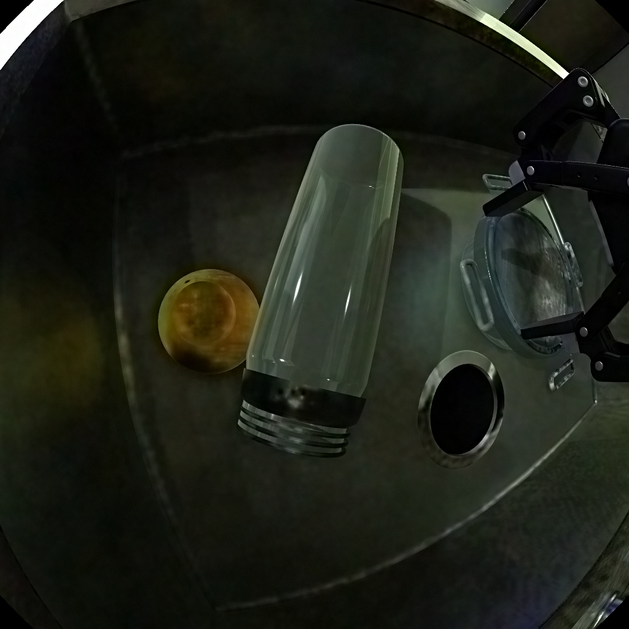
- Tell me if the bottle would slide into a 0.04 metres opening without touching the sides.
- Nope.
- How far is the bottle from me, looking through this camera? Report lengths in m.
- Around 0.147 metres.
